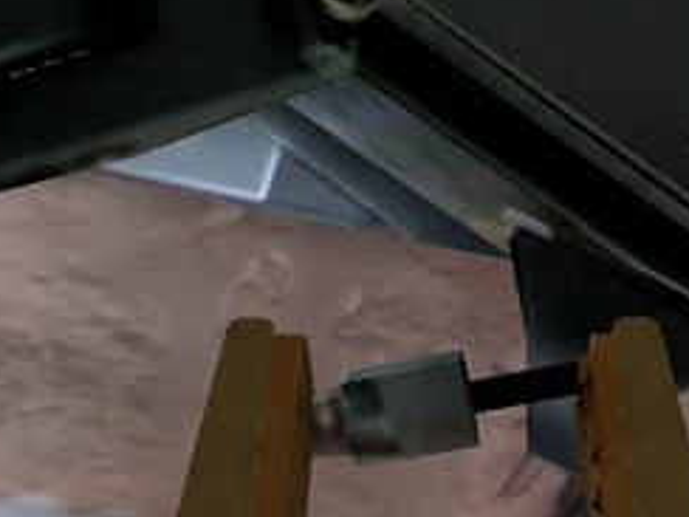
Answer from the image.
**Question:** What's the z-distance of the point at (458, 52) from the camera?
**Answer:** 12.6cm.

**Question:** Tell me how far into the scene the small metal cylinder located at (405, 419) sits, measured from the camera.
**Answer:** 11.2cm.

**Question:** Please report the distance between the lens and the point at (18, 365).
**Answer:** 21.7cm.

**Question:** If you stretched a string from the point at (139, 193) straight to the point at (289, 490), how long would it be?
**Answer:** 11.0cm.

**Question:** From where the camera stands, is the point at (139, 193) or the point at (247, 105) closer?
**Answer:** The point at (247, 105).

**Question:** depth of the point at (393, 425)
**Answer:** 11.2cm.

**Question:** From where the camera stands, is the point at (501, 159) or the point at (289, 490) closer?
**Answer:** The point at (289, 490).

